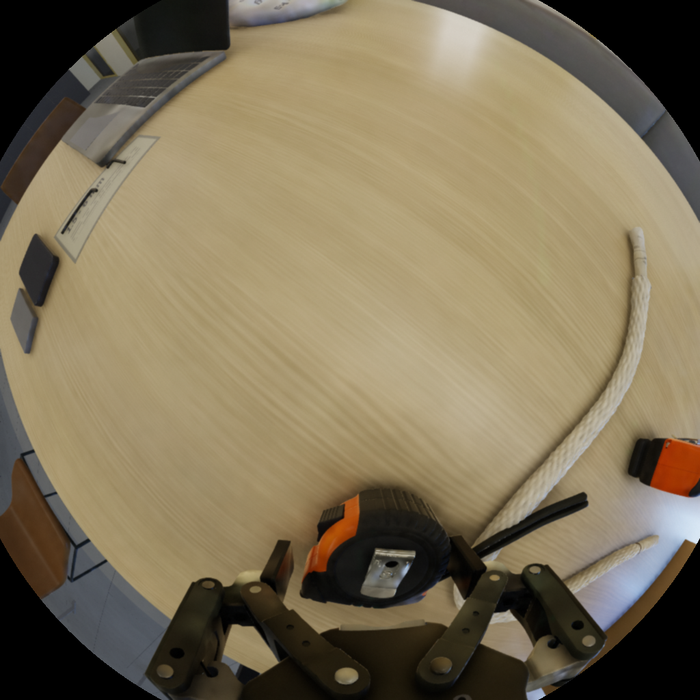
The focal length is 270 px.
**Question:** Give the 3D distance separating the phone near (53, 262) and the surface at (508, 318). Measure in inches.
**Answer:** 15.6

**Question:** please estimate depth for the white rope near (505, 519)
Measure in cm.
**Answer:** 12.3

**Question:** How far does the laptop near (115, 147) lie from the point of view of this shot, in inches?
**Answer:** 6.1

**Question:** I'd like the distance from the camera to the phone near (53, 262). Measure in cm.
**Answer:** 14.7

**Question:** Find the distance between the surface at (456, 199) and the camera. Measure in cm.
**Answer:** 15.0

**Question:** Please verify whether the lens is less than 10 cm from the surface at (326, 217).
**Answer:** No

